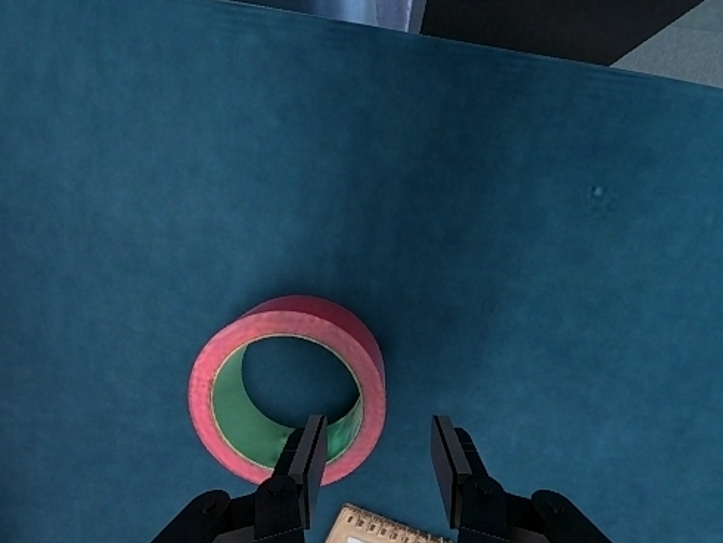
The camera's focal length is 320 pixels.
what is distance of the pink tape roll near (223, 434) to the camera
Use a full sentence.
The camera sees the pink tape roll near (223, 434) at a depth of 169 mm.
Pick the farther one: pixel (143, 486) or pixel (673, 142). Use a full sentence.
In terms of distance to the camera, between pixel (143, 486) and pixel (673, 142) the larger belongs to pixel (143, 486).
For this image, determine the depth of pixel (433, 315). Use a full sentence.
Along the camera's viewing axis, pixel (433, 315) is 191 mm out.
camera to pixel (419, 300) distance pls
Use a full sentence.
From where the picture was taken, pixel (419, 300) is about 191 mm away.
